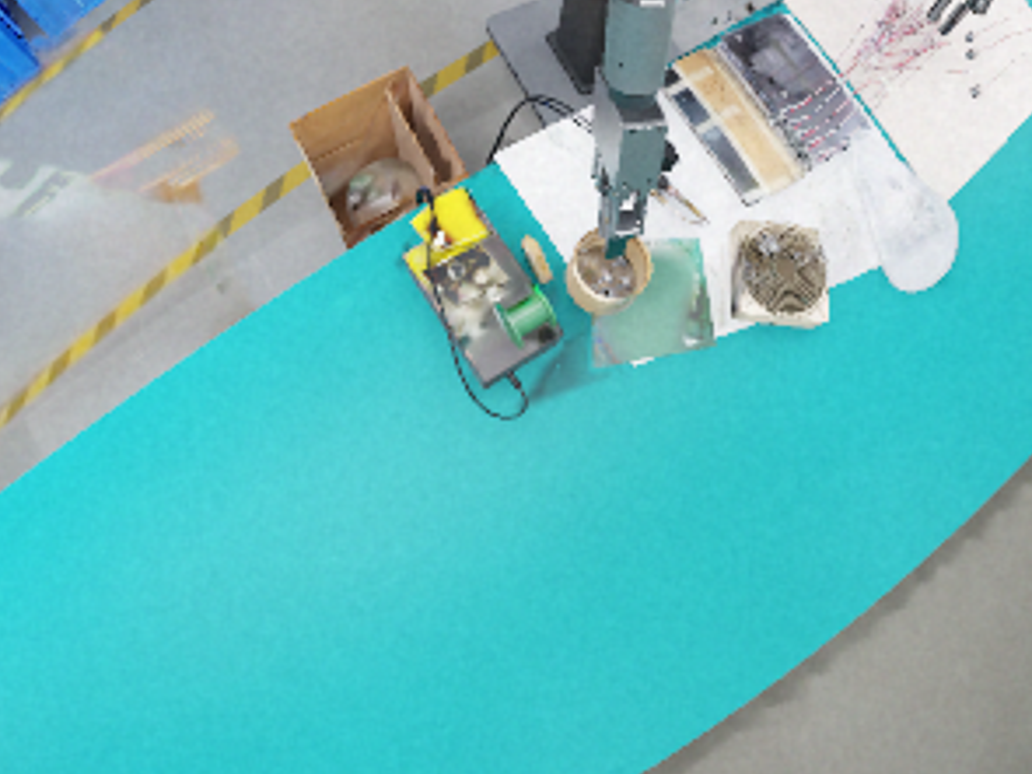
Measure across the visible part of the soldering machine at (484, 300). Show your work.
Actual size ≈ 20.1 cm
Edge pixels: (424, 207), (525, 363)
Size in pixels = sqrt((525 - 424)^2 + (363 - 207)^2) = 186 px
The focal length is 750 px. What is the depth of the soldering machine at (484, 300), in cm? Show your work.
Depth = focal length * actual size / size in pixels = 750 * 20.1 / 186 = 81.0 cm
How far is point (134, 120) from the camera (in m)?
1.746
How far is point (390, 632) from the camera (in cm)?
81.9
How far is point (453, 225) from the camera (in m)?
0.782
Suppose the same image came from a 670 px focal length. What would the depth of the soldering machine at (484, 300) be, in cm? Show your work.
Depth = focal length * actual size / size in pixels = 670 * 20.1 / 186 = 72.4 cm
